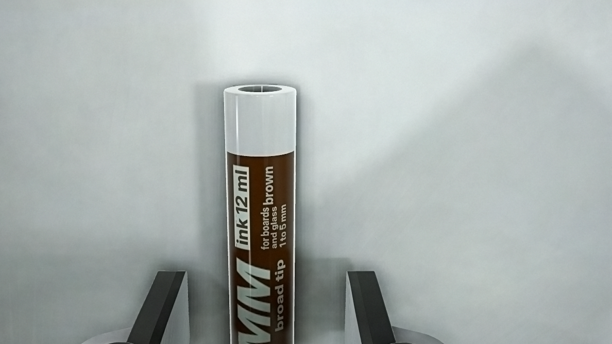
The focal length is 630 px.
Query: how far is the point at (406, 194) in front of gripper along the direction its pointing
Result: 0.005 metres
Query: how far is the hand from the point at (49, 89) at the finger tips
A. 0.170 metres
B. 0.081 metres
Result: B
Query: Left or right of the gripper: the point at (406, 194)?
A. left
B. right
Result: B
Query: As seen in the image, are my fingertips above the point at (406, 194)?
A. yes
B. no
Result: B
